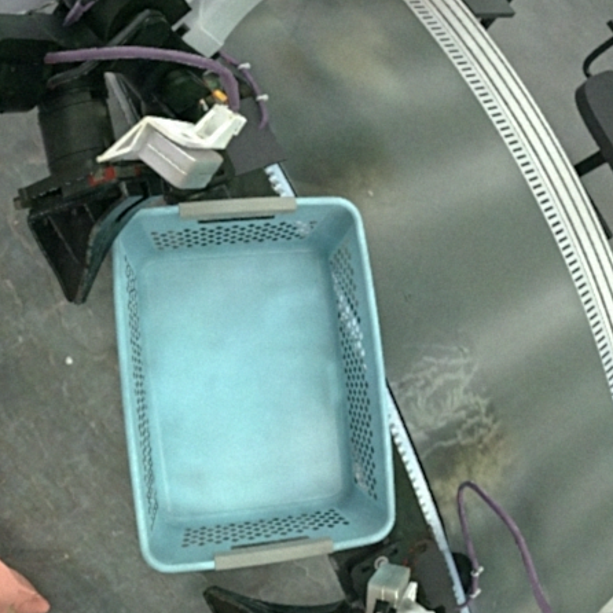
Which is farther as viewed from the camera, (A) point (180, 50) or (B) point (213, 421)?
(B) point (213, 421)

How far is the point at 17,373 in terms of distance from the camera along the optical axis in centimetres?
38.4

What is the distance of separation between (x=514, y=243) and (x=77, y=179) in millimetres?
517

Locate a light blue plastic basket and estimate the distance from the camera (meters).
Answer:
(256, 441), 0.433 meters

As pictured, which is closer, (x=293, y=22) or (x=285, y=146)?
(x=285, y=146)

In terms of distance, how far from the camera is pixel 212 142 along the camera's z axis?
29.0cm

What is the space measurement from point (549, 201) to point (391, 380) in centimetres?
38.1

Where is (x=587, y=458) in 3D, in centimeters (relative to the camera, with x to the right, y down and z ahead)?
(40.7, 19.9, 55.0)

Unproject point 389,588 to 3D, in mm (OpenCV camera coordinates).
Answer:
(65, 189, 272)

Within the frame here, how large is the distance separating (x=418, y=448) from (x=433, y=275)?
0.194 metres

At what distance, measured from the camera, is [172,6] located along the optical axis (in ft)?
0.890

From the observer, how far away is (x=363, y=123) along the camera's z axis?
1.764 feet

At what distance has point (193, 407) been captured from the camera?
0.424 meters

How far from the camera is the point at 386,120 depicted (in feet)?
1.800

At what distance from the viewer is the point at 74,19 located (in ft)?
0.819

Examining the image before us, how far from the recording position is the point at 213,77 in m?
0.553

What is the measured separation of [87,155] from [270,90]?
0.952 feet
